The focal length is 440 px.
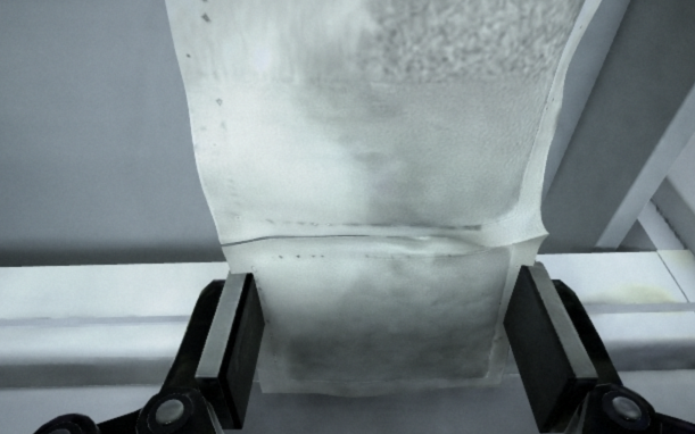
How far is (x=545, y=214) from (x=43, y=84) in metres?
0.33

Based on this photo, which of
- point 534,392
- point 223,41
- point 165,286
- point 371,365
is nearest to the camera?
point 223,41

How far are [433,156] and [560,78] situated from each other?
1.21 inches

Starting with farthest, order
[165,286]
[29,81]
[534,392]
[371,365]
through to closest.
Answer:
[29,81]
[165,286]
[371,365]
[534,392]

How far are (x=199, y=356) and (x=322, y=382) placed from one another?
2.07 inches

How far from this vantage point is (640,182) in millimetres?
215

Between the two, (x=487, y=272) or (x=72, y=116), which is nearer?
(x=487, y=272)

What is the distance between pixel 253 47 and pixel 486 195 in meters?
0.05

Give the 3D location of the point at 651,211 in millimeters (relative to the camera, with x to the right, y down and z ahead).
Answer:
(175, -3, 250)

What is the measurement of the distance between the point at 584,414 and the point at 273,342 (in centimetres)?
8.1

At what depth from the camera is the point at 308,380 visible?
0.14 m

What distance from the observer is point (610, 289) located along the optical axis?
0.701 feet

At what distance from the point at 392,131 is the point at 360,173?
0.43 inches

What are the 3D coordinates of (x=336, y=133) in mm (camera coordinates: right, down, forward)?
(-2, -16, 82)

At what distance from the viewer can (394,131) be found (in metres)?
0.08

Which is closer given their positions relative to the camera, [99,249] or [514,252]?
[514,252]

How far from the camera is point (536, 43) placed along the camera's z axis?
0.07 m

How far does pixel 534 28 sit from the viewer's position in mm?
73

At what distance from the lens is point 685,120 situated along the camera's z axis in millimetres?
189

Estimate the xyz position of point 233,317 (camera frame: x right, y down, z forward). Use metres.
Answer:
(-0.026, 0.023, 0.099)

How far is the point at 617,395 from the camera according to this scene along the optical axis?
81 millimetres

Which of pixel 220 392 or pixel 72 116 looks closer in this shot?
pixel 220 392

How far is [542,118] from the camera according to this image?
0.09 meters
